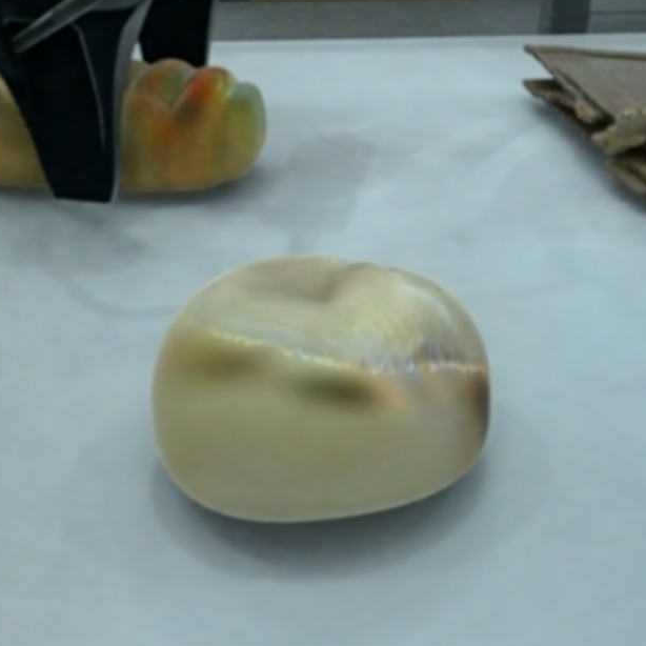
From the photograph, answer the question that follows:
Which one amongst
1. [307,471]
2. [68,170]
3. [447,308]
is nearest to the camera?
[307,471]

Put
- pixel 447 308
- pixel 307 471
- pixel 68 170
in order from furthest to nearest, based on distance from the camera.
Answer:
pixel 68 170 > pixel 447 308 > pixel 307 471

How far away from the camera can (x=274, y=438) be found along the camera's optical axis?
0.184m

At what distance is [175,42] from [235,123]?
0.270ft

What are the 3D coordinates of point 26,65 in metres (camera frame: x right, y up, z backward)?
(-0.091, 0.079, -0.295)

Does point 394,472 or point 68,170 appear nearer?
point 394,472

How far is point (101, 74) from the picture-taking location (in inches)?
11.23

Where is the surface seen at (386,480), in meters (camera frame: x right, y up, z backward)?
(0.012, -0.030, -0.191)

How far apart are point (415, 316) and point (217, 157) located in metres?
0.162

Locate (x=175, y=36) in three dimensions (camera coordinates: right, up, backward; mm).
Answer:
(-61, 118, -398)

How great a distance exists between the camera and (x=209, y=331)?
19.3 centimetres

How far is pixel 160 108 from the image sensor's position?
336 millimetres

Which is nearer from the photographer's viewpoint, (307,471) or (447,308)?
(307,471)

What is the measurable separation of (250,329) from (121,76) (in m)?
0.137

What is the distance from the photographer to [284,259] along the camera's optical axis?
22.0 centimetres

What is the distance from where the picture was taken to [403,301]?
7.93 inches

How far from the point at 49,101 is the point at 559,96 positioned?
0.698 feet

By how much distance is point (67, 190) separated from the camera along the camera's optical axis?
320 mm

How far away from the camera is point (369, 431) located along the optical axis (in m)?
0.187

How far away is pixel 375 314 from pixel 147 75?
18.5 centimetres

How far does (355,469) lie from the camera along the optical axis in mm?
187
